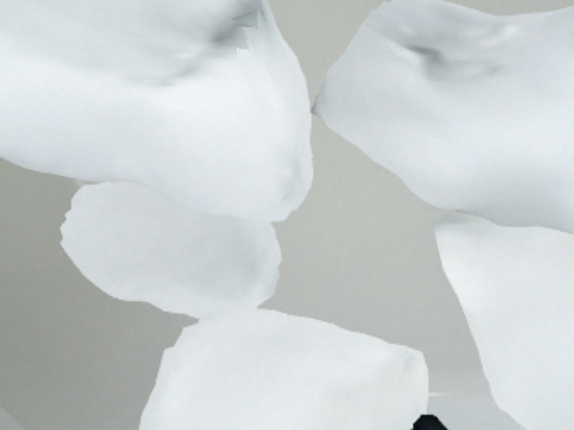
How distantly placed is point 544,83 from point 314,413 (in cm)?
5.1

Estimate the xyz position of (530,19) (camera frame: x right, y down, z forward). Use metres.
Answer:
(0.034, -0.028, 0.125)

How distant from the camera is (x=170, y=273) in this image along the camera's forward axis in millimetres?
153

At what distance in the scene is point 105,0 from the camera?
12.8 centimetres

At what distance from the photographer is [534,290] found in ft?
0.478

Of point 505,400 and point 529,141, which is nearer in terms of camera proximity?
point 529,141

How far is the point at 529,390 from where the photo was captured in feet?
0.484

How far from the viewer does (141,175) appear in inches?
5.37

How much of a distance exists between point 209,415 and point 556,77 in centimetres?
5.9

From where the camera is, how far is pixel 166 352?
11.5 cm

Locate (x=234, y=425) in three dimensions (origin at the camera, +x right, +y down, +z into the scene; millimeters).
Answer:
(-6, 24, 104)

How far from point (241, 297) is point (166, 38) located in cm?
5.1

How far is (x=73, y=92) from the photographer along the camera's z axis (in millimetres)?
122

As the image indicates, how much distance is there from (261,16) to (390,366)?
0.172 ft

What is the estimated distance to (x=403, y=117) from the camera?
0.125m

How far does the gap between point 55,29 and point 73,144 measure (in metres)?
0.020

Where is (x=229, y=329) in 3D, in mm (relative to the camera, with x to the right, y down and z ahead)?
(-7, 14, 115)

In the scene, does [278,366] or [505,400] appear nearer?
[278,366]

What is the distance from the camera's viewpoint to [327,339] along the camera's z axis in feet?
0.381

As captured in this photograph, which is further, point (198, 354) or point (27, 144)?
point (27, 144)
